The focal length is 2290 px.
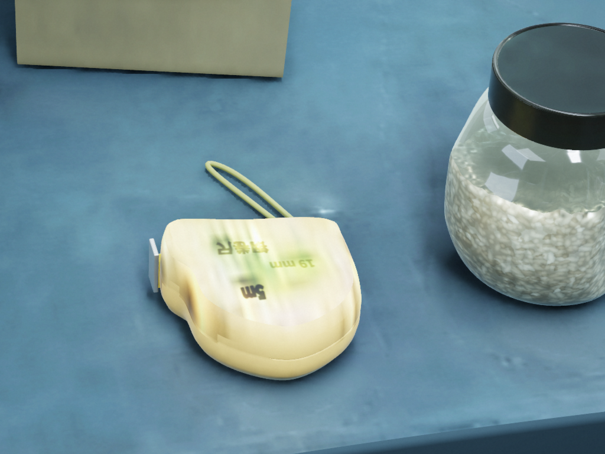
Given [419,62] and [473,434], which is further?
[419,62]

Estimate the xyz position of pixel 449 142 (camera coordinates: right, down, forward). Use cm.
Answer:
(6.6, -3.8, 103.5)

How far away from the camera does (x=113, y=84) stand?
105.6 cm

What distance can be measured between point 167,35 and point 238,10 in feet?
0.116

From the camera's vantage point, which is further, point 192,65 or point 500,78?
point 192,65

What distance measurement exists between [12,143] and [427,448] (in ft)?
0.823

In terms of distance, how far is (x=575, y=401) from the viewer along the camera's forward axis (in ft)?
2.971

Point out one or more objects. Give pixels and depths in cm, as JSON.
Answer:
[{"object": "yellow tape measure", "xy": [250, 281], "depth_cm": 90.0}]

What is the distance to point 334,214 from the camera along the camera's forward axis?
0.989 m

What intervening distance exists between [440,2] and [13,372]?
0.334 meters

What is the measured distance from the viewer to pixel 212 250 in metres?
0.913

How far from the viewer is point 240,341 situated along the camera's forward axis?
88.9cm

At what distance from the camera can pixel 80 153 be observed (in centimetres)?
101.3

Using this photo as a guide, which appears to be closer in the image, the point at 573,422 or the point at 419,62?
the point at 573,422

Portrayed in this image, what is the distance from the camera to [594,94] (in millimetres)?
897

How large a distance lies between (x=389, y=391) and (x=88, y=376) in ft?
0.389

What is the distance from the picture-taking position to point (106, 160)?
1.010 metres

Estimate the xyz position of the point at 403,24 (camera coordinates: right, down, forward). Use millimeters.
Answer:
(49, -98, 1108)
